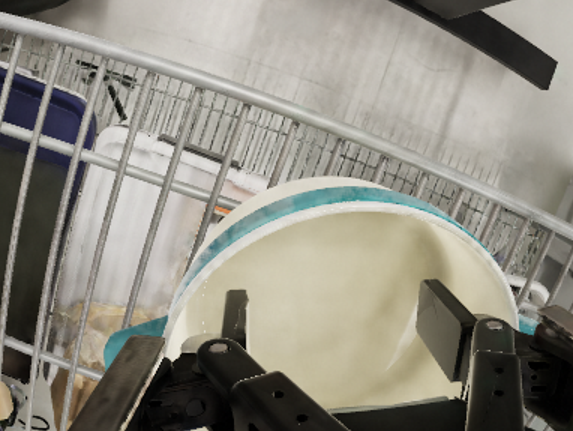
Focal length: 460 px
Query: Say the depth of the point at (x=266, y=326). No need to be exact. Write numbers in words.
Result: Eight inches.
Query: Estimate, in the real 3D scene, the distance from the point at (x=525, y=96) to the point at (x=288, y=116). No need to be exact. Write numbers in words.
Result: Thirty-eight inches.
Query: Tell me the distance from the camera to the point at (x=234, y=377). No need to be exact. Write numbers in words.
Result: Four inches.
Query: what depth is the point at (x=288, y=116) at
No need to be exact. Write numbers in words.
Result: Seven inches.
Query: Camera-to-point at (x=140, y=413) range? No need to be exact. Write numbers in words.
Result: Four inches.
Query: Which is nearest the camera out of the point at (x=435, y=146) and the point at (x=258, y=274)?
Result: The point at (x=258, y=274).
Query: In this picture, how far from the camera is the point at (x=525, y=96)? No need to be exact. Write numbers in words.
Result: Thirty-seven inches.
